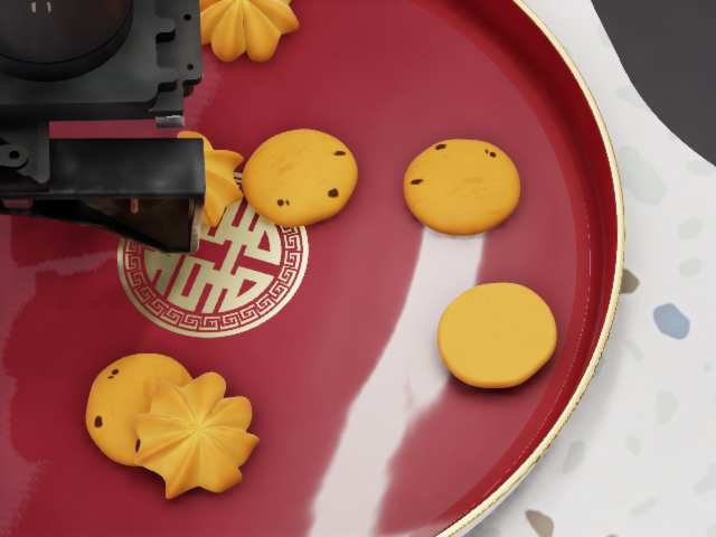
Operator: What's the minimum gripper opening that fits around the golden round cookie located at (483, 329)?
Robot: 42 mm
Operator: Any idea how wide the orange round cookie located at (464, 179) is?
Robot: 43 mm
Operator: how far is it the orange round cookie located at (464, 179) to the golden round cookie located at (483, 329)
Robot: 63 mm
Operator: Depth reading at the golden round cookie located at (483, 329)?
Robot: 776 mm
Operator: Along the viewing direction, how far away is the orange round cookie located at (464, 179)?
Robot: 807 mm
